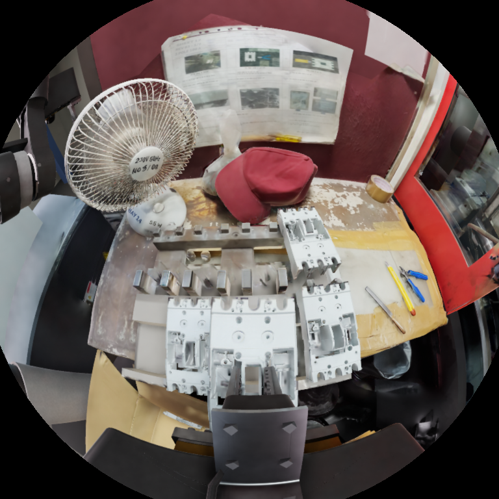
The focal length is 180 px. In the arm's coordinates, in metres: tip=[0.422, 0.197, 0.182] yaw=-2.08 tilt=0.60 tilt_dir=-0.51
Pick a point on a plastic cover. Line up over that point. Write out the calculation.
Plastic cover: at (192, 328)
Spot straight below the gripper: (251, 366)
Error right in the picture ≈ -0.076 m
Error up in the picture ≈ 0.049 m
Picture right, in the arm's axes = (cos(yaw), sin(yaw)) = (cos(-2.08), sin(-2.08)) = (-0.487, -0.873)
Picture up, in the arm's axes = (-sin(yaw), cos(yaw)) = (0.873, -0.487)
Move = error right × picture right + error up × picture up = -0.076 × (-0.487, -0.873) + 0.049 × (0.873, -0.487) = (0.080, 0.042) m
Goal = tip + move = (0.422, 0.197) + (0.080, 0.042) = (0.502, 0.239) m
Length of the move = √(0.080² + 0.042²) = 0.090 m
Lined up before the move (within 0.02 m)? 0.090 ≥ 0.02, so no
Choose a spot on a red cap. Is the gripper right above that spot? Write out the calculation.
Red cap: at (288, 177)
Spot straight below the gripper: (251, 366)
Error right in the picture ≈ 0.084 m
Error up in the picture ≈ 0.367 m
Picture right, in the arm's axes = (cos(yaw), sin(yaw)) = (cos(-2.08), sin(-2.08)) = (-0.487, -0.873)
Picture up, in the arm's axes = (-sin(yaw), cos(yaw)) = (0.873, -0.487)
Move = error right × picture right + error up × picture up = 0.084 × (-0.487, -0.873) + 0.367 × (0.873, -0.487) = (0.279, -0.252) m
Goal = tip + move = (0.422, 0.197) + (0.279, -0.252) = (0.701, -0.055) m
Length of the move = √(0.279² + (-0.252)²) = 0.376 m
Lined up (within 0.02 m)? 0.376 ≥ 0.02, so no
